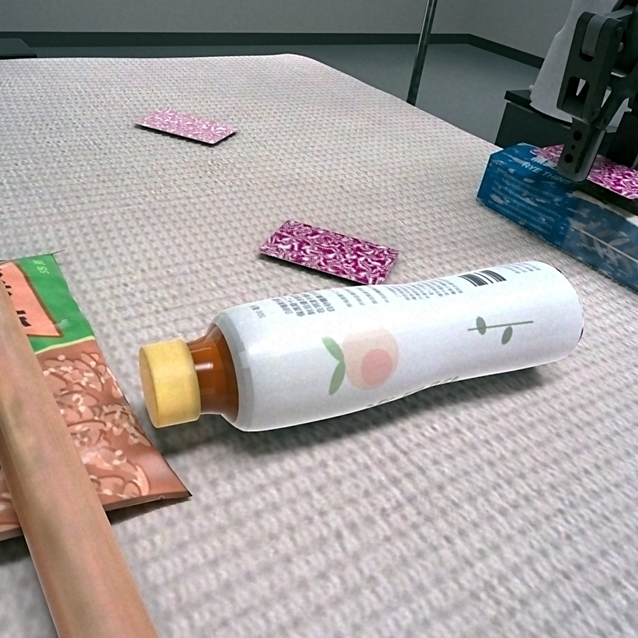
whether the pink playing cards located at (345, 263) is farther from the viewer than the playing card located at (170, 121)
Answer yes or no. no
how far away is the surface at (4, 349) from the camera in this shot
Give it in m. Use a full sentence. The distance between the camera and the surface at (4, 349) comes out to 0.239 metres.
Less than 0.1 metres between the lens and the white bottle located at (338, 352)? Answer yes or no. no
